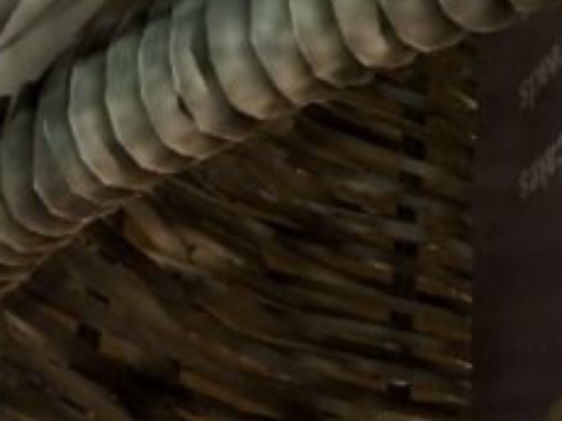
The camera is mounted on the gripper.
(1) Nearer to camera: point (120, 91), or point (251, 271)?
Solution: Point (120, 91)
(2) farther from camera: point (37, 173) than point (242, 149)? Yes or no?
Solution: No
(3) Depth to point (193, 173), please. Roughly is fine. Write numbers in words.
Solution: Twenty-seven centimetres
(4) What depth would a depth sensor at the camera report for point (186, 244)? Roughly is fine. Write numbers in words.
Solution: Twenty-seven centimetres
